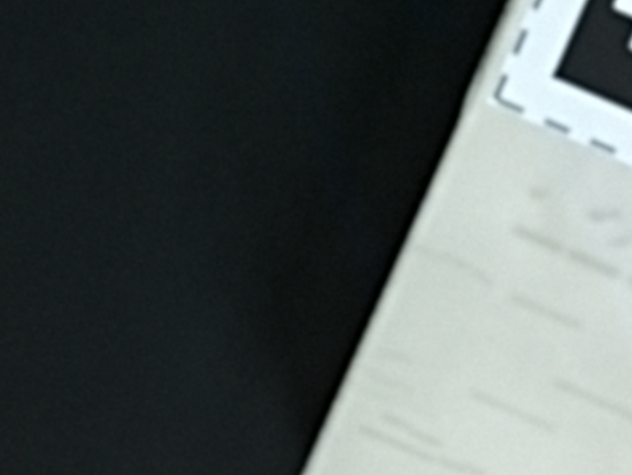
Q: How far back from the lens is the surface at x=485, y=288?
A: 0.115 metres.
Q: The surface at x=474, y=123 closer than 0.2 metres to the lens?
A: Yes.
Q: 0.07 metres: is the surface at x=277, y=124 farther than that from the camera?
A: Yes.
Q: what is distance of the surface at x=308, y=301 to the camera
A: 0.147 metres.
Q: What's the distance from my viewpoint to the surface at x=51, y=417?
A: 0.147 metres.
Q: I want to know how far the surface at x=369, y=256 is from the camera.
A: 0.147 metres.
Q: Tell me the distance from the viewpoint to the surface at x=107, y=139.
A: 0.149 metres.
